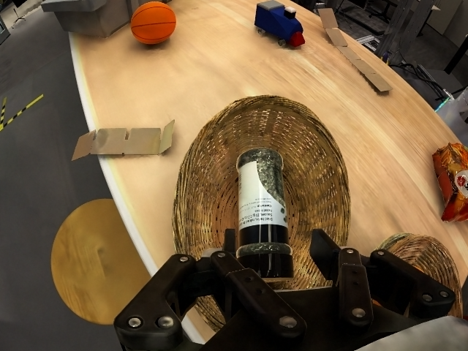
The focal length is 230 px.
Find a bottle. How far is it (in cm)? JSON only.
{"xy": [259, 173], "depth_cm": 21.4}
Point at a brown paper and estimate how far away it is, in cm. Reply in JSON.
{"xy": [384, 86], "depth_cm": 35.8}
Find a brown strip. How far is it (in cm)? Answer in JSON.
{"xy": [146, 145], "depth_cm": 28.2}
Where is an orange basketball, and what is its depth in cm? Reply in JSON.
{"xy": [161, 18], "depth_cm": 33.0}
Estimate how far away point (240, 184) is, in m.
0.225
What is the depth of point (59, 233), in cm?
50.6
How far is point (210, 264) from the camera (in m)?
0.111
